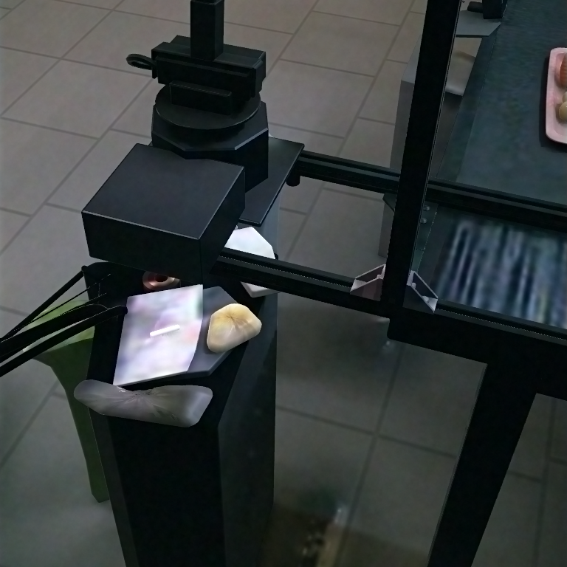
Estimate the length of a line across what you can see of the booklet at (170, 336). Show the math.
True size ≈ 8.6 cm
Endpoints: (122, 329), (197, 341)
Size in the image = √((197 − 122)² + (341 − 329)²) = 76 px
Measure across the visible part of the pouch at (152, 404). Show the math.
True size ≈ 13.6 cm
Endpoints: (76, 400), (206, 407)
Size in the image = √((206 − 76)² + (407 − 400)²) = 130 px
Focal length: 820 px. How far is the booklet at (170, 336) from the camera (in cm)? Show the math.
Depth = focal length × true size / size in the image = 820 × 8.6 / 76 = 92.8 cm
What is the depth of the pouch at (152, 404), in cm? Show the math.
Depth = focal length × true size / size in the image = 820 × 13.6 / 130 = 85.8 cm
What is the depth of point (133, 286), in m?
0.985
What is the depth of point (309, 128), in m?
2.279
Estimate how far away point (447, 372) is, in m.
1.662
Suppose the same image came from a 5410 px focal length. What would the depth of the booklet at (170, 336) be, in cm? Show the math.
Depth = focal length × true size / size in the image = 5410 × 8.6 / 76 = 612.2 cm
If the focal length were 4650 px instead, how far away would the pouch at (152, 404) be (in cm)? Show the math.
Depth = focal length × true size / size in the image = 4650 × 13.6 / 130 = 486.5 cm
